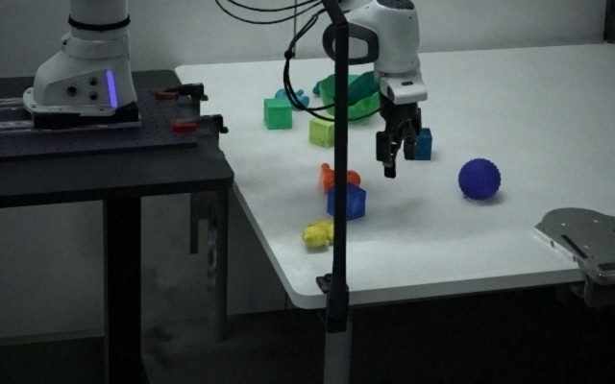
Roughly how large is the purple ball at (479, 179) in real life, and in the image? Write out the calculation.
True size ≈ 8.5 cm
Edge pixels: (479, 158), (479, 200)
Apparent size = 200 - 158 = 42 px
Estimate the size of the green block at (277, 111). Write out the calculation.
True size ≈ 7.4 cm
Edge pixels: (277, 97), (277, 129)
Apparent size = 129 - 97 = 32 px
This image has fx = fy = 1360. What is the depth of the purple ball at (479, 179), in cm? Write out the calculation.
Depth = focal length * true size / apparent size = 1360 * 8.5 / 42 = 275.2 cm
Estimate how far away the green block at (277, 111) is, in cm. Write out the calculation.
Depth = focal length * true size / apparent size = 1360 * 7.4 / 32 = 314.5 cm
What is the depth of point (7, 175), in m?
2.497
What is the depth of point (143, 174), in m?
2.526
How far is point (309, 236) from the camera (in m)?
2.511
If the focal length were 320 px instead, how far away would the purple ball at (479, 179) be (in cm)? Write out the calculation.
Depth = focal length * true size / apparent size = 320 * 8.5 / 42 = 64.8 cm
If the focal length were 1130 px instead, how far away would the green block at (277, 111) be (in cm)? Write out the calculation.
Depth = focal length * true size / apparent size = 1130 * 7.4 / 32 = 261.3 cm
